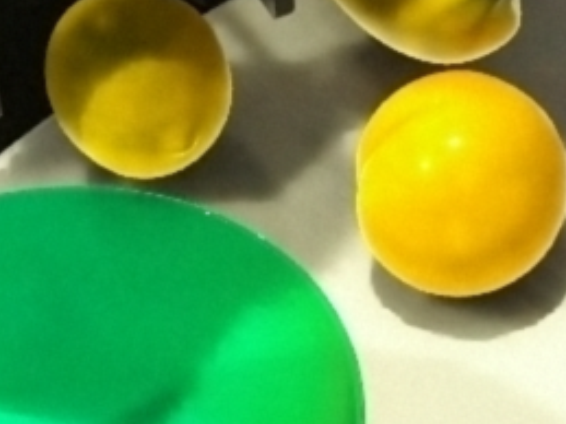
- Of the yellow orange toy fruit at (501,191) and the spot at pixel (505,60), which one is farther from the camera?
= spot at pixel (505,60)
- Find the depth of the toy lemon at (127,99). I need it in inches.
= 24.5
- What distance is there between the toy lemon at (127,99) and the yellow orange toy fruit at (501,191), in inches?
= 4.4
- Can you tell how far the spot at pixel (481,77) is from the camera, in inches?
= 23.9
- The spot at pixel (162,175) is how far from the camera, in inches?
= 25.6
